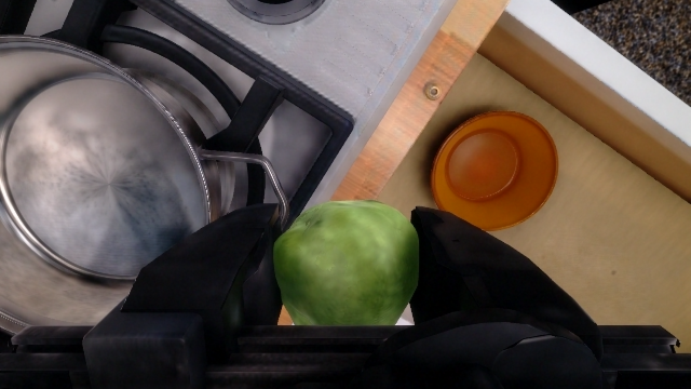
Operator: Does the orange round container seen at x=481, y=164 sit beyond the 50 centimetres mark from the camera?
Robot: No.
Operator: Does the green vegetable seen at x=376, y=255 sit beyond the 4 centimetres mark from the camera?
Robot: Yes.
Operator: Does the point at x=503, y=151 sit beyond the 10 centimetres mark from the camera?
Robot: Yes.
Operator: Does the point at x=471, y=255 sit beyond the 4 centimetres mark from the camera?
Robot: Yes.
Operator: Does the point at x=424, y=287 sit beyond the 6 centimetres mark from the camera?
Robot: Yes.
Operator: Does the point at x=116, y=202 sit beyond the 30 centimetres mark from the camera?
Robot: No.
